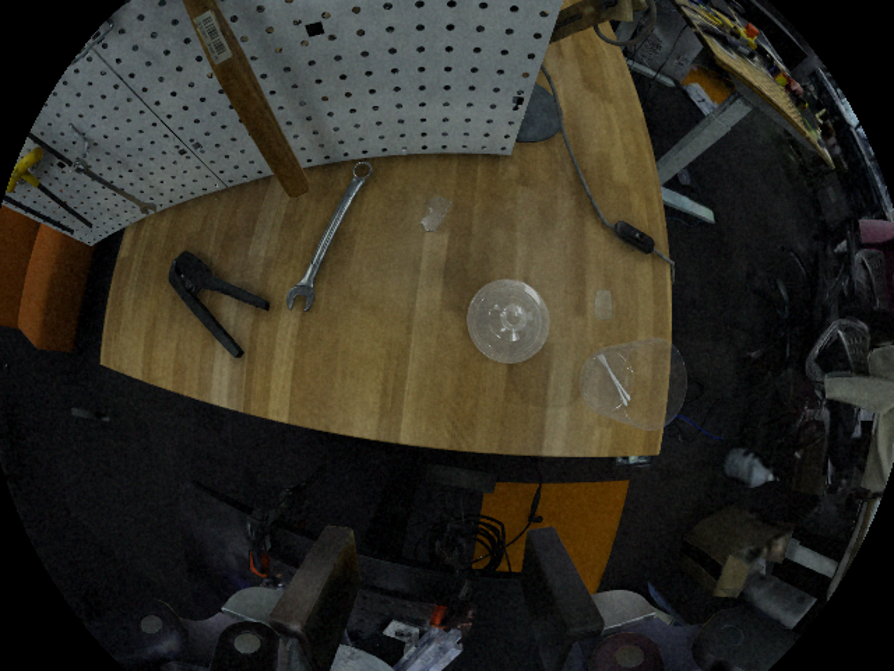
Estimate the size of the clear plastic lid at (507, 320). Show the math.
Actual span ≈ 9.2 cm
Opposite edges: (477, 290), (537, 350)
Apparent span = √((537 - 477)² + (350 - 290)²) = 85 px
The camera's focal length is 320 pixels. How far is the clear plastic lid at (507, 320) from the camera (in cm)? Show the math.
Distance from the camera = focal length · actual span / apparent span = 320 · 9.2 / 85 = 34.6 cm
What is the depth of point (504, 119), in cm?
30.3
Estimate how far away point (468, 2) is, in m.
0.15
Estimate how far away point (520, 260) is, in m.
0.36
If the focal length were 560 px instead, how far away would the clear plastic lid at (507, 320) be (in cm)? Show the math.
Distance from the camera = focal length · actual span / apparent span = 560 · 9.2 / 85 = 60.6 cm
